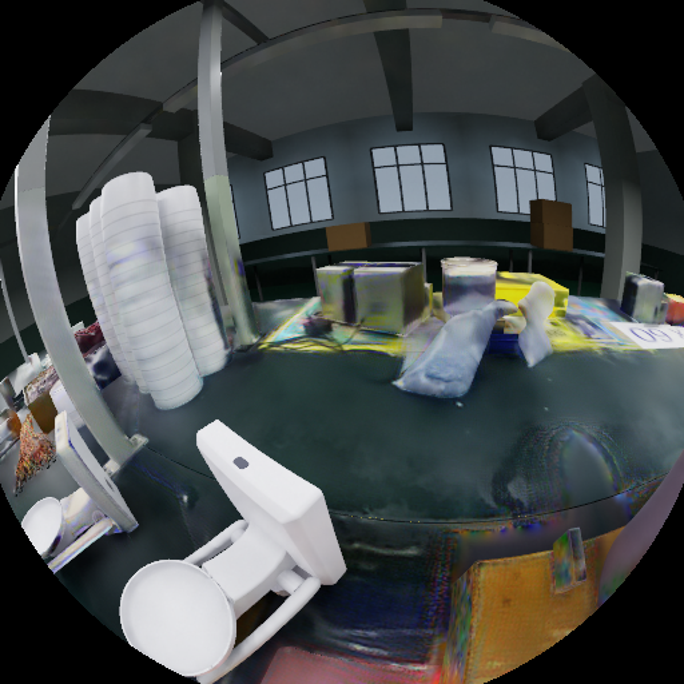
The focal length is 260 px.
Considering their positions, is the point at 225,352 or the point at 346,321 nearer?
the point at 225,352

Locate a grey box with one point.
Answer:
[628,305]

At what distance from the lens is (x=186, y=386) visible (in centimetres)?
41.4

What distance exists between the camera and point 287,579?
0.12 meters

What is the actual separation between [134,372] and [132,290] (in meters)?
0.24

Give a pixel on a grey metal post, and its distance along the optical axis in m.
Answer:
(56, 329), 0.174 m

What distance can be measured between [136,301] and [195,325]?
15.5 centimetres

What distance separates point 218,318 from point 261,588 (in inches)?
19.92

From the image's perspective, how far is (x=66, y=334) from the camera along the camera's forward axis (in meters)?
0.19

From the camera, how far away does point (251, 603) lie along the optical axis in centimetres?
10.4

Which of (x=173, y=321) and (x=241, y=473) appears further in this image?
(x=173, y=321)

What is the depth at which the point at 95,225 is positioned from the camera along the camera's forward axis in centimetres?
30.0

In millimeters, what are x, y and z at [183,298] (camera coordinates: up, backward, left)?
(87, -441, 319)

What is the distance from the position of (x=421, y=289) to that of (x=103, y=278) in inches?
28.20

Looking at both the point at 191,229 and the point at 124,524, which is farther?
the point at 191,229

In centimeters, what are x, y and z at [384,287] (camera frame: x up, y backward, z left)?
(11.7, -53.7, -9.1)

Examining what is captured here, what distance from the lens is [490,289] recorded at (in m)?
0.44

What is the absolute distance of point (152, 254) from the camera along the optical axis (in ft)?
1.07

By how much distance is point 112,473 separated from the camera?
238 mm
